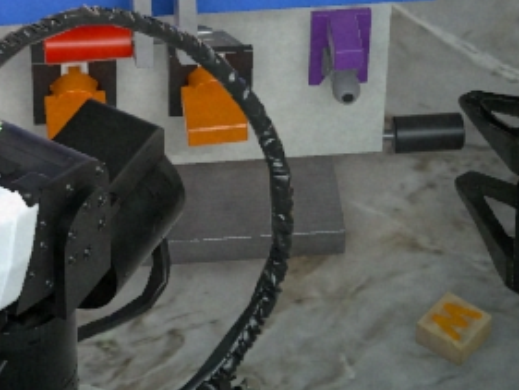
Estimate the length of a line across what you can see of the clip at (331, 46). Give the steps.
True size ≈ 3.0 cm
Edges: (310, 46), (369, 46)
Size in the image = 369 - 310 = 59 px
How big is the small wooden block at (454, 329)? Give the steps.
True size ≈ 3.3 cm
Edges: (426, 313), (481, 345)
Size in the image = sqrt((481 - 426)^2 + (345 - 313)^2) = 64 px
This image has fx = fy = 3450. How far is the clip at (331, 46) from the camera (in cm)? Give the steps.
Distance = focal length * true size / size in the image = 3450 * 3.0 / 59 = 175.4 cm
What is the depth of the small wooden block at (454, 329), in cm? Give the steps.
Distance = focal length * true size / size in the image = 3450 * 3.3 / 64 = 177.9 cm
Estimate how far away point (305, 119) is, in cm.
176.7
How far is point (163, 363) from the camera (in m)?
1.791
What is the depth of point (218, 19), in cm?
171.6
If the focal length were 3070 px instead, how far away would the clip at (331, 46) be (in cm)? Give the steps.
Distance = focal length * true size / size in the image = 3070 * 3.0 / 59 = 156.1 cm
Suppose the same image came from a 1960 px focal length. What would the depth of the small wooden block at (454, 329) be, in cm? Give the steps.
Distance = focal length * true size / size in the image = 1960 * 3.3 / 64 = 101.1 cm
